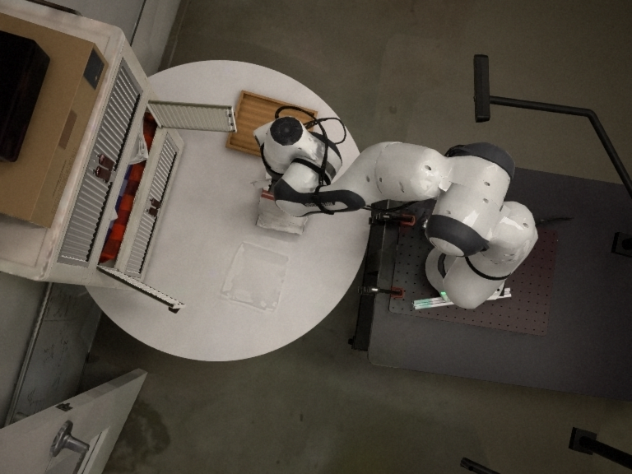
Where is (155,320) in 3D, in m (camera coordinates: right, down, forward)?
(-0.469, 0.245, 1.912)

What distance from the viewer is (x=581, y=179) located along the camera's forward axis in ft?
6.262

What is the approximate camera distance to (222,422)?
261.0cm

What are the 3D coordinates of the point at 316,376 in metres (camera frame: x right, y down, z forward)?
(0.002, 0.567, 2.654)

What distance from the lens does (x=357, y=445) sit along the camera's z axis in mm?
2635

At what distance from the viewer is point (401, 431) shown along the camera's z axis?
2.653 metres

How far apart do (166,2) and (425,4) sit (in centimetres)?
111.7

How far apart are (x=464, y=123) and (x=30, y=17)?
201.9 centimetres

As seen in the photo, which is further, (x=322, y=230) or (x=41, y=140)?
(x=322, y=230)

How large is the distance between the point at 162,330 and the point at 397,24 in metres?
1.719

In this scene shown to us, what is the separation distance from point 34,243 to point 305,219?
0.949 m

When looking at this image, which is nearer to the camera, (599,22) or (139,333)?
(139,333)

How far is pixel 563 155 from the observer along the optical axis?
282.7 cm

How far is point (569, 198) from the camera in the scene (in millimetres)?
1900

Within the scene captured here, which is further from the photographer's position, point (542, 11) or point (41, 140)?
point (542, 11)

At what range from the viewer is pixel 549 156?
282.2cm

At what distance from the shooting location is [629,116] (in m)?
2.867
